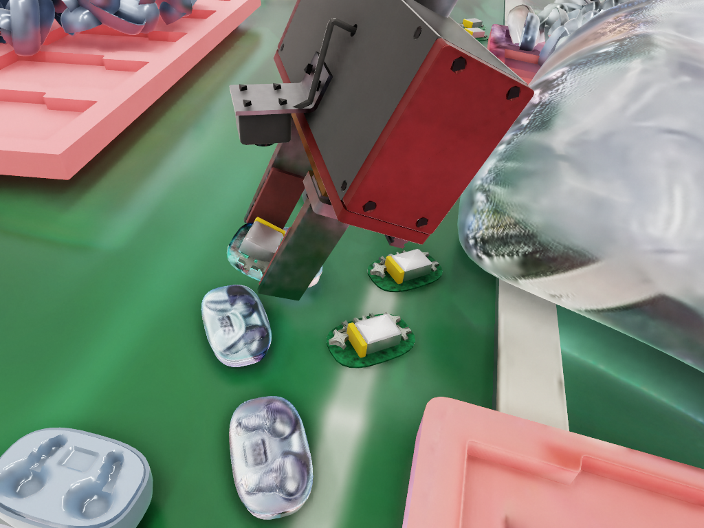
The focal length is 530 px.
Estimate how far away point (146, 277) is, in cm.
34.3
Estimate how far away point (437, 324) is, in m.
0.335
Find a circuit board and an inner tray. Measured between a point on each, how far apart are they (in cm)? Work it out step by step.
Circuit board: at (366, 346), depth ≈ 30.0 cm
Inner tray: at (223, 317), depth ≈ 30.8 cm
Difference across the image ≈ 8.5 cm
Depth difference = 30.8 − 30.0 = 0.8 cm
Distance = √(difference across the image² + depth difference²) = √(8.5² + 0.8²) = 8.5 cm
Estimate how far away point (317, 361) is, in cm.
30.3
